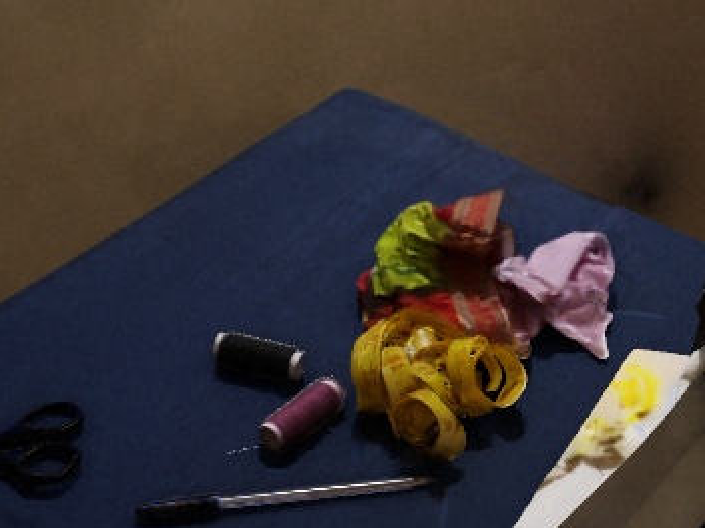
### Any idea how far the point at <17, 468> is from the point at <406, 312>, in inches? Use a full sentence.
The straight-line distance between the point at <17, 468> and the point at <406, 312> is 9.4 in.

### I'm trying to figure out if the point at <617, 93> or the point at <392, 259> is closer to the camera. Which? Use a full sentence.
Measured from the camera, the closer of the point at <617, 93> and the point at <392, 259> is the point at <392, 259>.

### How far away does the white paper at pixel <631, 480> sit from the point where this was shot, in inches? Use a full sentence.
The camera's distance to the white paper at pixel <631, 480> comes out to 22.5 in.

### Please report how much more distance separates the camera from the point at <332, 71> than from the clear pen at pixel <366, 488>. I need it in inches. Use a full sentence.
The depth of the point at <332, 71> exceeds that of the clear pen at pixel <366, 488> by 22.1 in.

